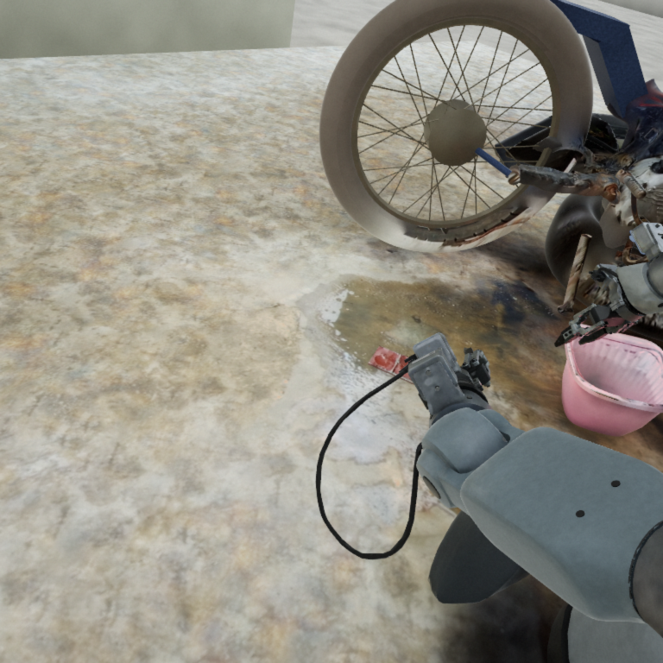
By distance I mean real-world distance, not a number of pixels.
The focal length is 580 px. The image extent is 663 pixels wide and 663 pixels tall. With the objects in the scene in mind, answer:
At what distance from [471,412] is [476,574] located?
308 mm

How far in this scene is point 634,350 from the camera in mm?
1164

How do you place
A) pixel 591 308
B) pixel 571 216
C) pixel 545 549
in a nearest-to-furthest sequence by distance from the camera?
pixel 545 549, pixel 591 308, pixel 571 216

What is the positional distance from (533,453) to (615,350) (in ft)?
2.721

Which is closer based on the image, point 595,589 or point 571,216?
point 595,589

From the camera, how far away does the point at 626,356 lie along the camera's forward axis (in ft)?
3.855

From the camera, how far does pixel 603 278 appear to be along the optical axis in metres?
0.947

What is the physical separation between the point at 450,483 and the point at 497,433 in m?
0.067

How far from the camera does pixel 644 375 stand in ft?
3.779

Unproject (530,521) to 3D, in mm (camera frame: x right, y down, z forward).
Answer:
(135, 129, 395)

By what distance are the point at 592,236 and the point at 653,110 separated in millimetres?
312

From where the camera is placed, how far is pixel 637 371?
3.831ft

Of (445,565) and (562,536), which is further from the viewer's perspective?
(445,565)

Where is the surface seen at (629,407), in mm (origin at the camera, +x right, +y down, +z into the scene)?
(514, 130, 1004)

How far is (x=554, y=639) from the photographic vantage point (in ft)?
2.239

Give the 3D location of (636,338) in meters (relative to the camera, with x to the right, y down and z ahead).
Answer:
(0.608, 0.015, 1.161)

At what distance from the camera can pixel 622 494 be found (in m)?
0.370

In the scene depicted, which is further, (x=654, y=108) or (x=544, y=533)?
(x=654, y=108)

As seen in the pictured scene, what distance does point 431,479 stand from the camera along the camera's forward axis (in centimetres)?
55.5

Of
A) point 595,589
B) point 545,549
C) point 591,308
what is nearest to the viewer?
point 595,589

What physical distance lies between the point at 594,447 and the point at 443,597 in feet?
1.423

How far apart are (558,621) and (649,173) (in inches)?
36.44

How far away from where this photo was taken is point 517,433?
532mm
